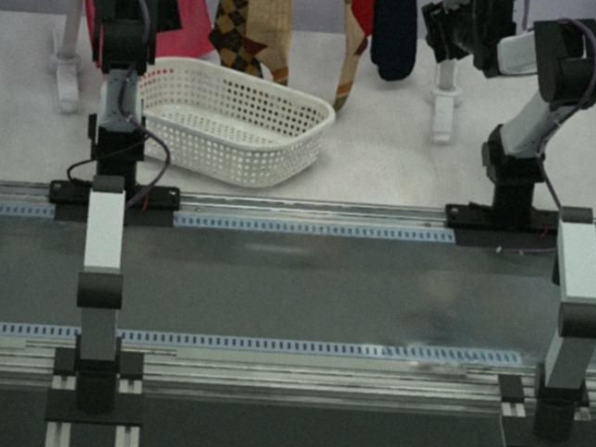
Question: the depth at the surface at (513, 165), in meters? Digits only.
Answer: 4.29

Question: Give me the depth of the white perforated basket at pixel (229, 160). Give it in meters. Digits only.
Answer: 4.36

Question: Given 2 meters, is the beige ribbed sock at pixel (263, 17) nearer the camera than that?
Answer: No.

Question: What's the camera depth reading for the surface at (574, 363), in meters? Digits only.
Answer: 3.62

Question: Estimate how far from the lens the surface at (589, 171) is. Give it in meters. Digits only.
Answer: 4.56

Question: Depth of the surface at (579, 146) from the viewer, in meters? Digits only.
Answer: 4.65

